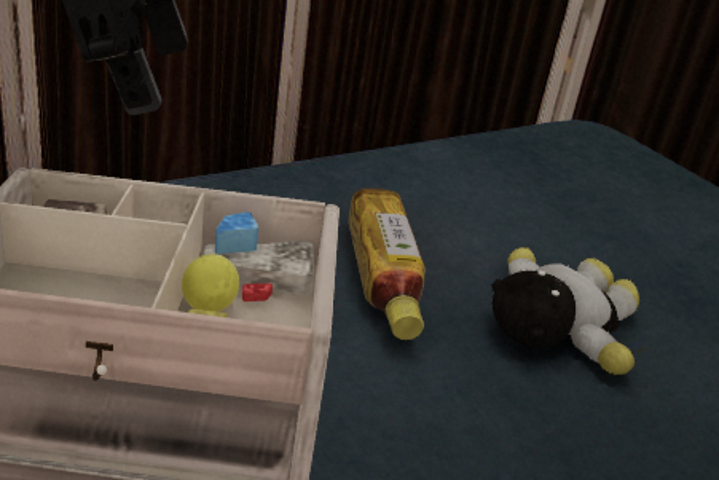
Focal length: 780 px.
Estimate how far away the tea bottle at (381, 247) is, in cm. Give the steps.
Actual span ~ 6.5 cm
Edge pixels: (355, 254), (414, 240)
Span in pixels = sqrt((414 - 355)**2 + (254 - 240)**2) = 61 px
Depth = focal length * actual span / span in pixels = 780 * 6.5 / 61 = 83.1 cm
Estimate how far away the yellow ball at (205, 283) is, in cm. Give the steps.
Actual span ~ 3.2 cm
Edge pixels: (182, 283), (239, 283)
Span in pixels = 239 - 182 = 57 px
Depth = focal length * actual span / span in pixels = 780 * 3.2 / 57 = 43.8 cm
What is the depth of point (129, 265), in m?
0.47
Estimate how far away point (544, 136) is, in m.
1.20
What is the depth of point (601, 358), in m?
0.72
